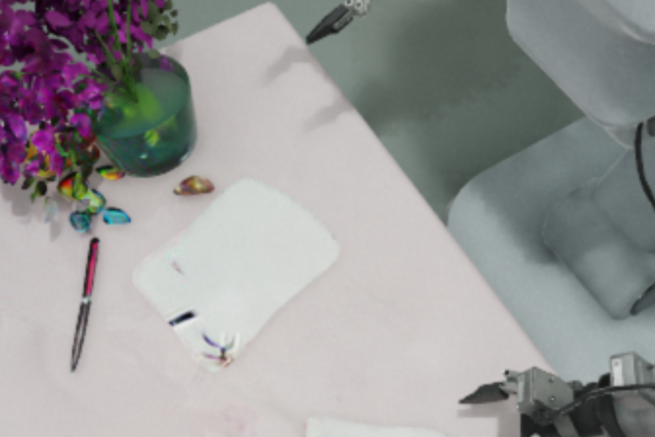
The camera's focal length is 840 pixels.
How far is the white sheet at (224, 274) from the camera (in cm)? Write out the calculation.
True size ≈ 24.4 cm
Edge pixels: (171, 326), (298, 202)
Apparent size = √((298 − 171)² + (326 − 202)²) = 177 px
Depth = focal length × true size ÷ apparent size = 840 × 24.4 ÷ 177 = 115.8 cm
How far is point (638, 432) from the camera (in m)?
0.792
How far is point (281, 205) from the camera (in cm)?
119.1
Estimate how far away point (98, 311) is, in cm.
111.6
